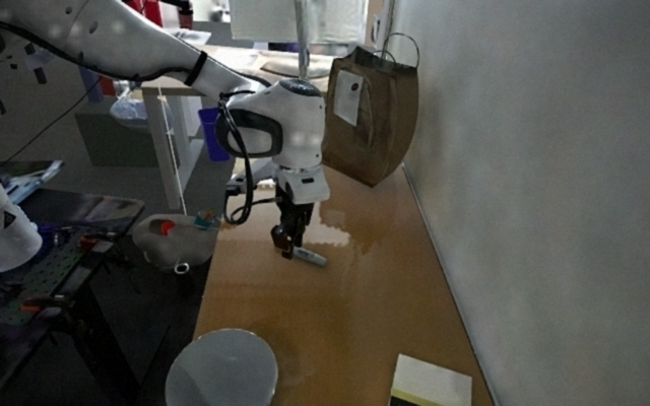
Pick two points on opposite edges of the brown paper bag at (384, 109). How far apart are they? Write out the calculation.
True size ≈ 28.0 cm
Opposite edges: (326, 103), (417, 113)
Size in pixels = sqrt((417 - 326)^2 + (113 - 103)^2) = 92 px
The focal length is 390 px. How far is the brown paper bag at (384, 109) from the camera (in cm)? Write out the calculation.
Distance = focal length * true size / size in pixels = 390 * 28.0 / 92 = 118.7 cm
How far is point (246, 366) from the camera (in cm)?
69.6
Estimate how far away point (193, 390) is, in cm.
65.7
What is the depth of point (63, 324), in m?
0.876
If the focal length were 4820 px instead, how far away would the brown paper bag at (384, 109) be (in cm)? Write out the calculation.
Distance = focal length * true size / size in pixels = 4820 * 28.0 / 92 = 1467.0 cm
